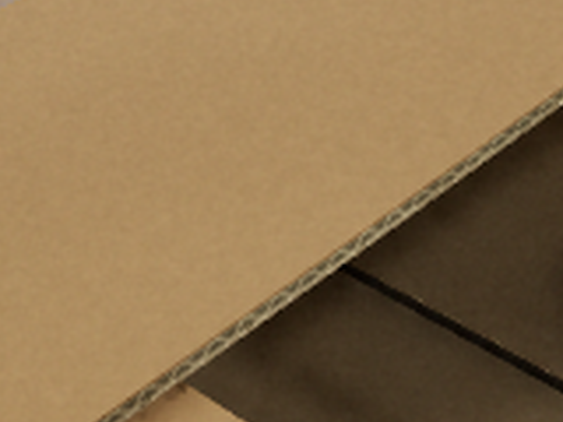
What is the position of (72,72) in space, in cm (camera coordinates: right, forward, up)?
(-4.2, 33.8, 2.8)

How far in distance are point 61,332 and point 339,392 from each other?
13.8 cm

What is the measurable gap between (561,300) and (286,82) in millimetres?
119

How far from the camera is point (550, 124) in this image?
0.468 metres

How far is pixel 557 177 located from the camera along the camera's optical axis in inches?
17.59

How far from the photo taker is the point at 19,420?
0.255 metres

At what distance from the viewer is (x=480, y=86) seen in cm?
30.7

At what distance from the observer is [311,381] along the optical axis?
0.401 metres

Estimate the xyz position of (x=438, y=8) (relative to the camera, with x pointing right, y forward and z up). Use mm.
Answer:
(32, 333, 41)

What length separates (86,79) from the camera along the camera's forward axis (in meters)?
0.335

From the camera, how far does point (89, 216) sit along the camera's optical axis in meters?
0.295

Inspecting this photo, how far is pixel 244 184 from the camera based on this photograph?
0.295 metres

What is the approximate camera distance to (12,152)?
0.317m

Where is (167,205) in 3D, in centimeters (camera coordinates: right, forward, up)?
(-2.0, 29.4, 0.1)
